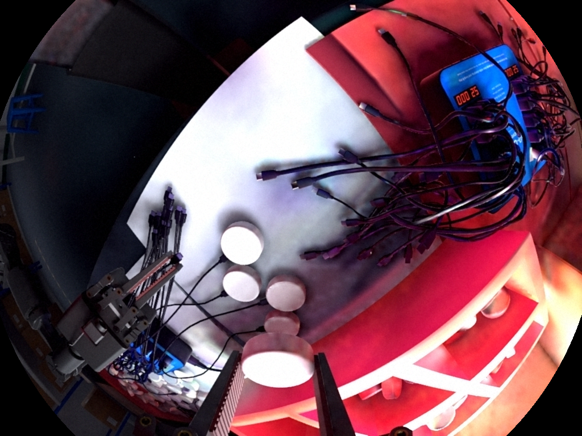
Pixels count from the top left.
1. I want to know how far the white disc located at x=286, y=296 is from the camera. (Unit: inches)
9.7 in
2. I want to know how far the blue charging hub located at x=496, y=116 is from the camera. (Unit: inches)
3.7 in
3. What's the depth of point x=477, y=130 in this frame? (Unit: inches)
4.6 in
